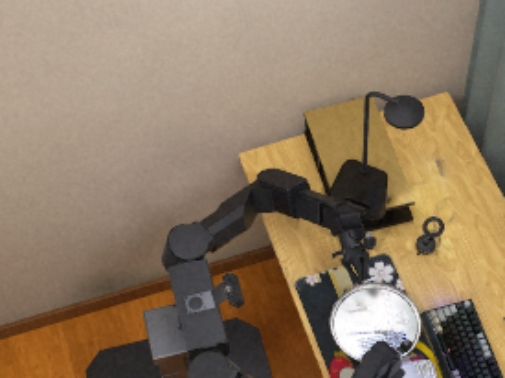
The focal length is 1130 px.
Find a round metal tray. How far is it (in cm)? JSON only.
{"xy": [382, 309], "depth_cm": 324.3}
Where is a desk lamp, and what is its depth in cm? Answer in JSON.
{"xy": [359, 177], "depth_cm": 332.4}
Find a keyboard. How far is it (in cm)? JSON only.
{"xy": [456, 338], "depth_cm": 313.5}
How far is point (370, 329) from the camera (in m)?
3.217
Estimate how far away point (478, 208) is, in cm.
337.5
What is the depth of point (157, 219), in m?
3.834
